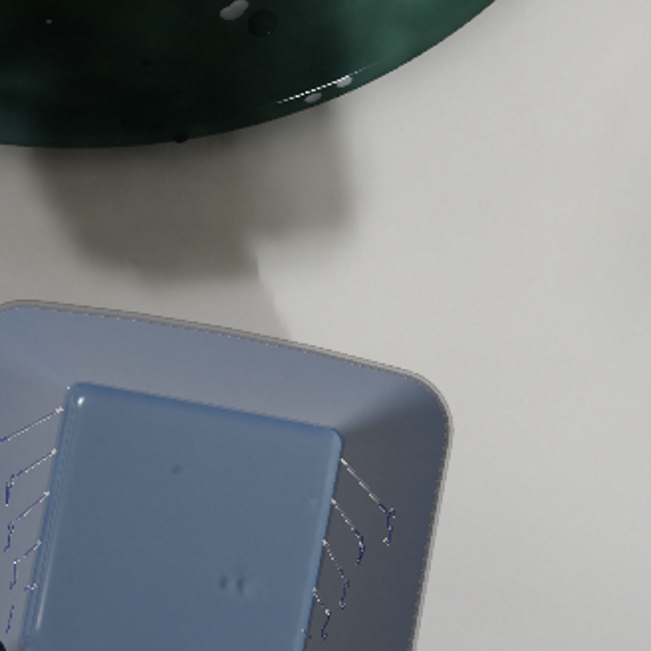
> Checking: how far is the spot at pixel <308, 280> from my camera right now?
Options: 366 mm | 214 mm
214 mm
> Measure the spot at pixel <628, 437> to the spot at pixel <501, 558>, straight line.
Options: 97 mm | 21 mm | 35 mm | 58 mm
35 mm
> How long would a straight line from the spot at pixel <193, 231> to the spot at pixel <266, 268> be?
16 mm
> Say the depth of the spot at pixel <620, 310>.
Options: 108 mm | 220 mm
220 mm
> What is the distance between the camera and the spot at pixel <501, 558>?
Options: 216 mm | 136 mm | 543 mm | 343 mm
216 mm
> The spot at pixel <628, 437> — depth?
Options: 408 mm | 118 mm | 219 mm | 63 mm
219 mm
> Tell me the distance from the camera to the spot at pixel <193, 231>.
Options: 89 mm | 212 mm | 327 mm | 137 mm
212 mm
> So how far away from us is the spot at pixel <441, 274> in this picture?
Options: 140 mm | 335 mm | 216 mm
216 mm
